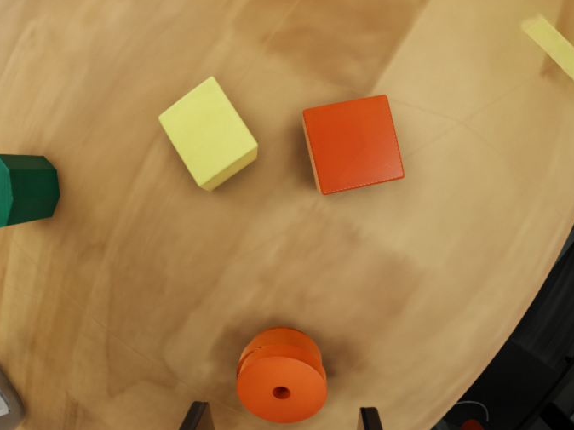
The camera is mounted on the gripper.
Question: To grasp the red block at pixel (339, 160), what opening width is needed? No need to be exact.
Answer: 3cm

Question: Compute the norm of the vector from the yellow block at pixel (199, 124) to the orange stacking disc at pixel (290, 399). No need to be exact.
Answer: 11cm

